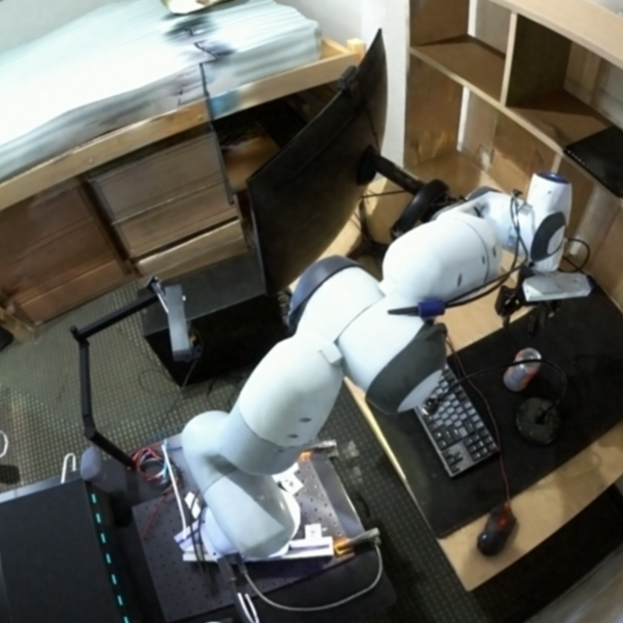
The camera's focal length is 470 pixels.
Q: The black computer monitor at pixel column 289, row 213 or the spot at pixel column 342, row 364, which one's closer?
[A] the spot at pixel column 342, row 364
[B] the black computer monitor at pixel column 289, row 213
A: A
Q: What distance is the black gooseneck stand at pixel column 532, row 426 from the camera at?
[A] 215 millimetres
[B] 1037 millimetres
[C] 472 millimetres
[D] 98 millimetres
A: B
Q: closest to cam between the spot at pixel column 79, row 493 and the spot at pixel column 514, row 581?
[A] the spot at pixel column 514, row 581
[B] the spot at pixel column 79, row 493
A: B
Q: Given the spot at pixel column 455, row 535 and the spot at pixel column 243, row 374, return the one farther from the camera.
[A] the spot at pixel column 243, row 374
[B] the spot at pixel column 455, row 535
A: A
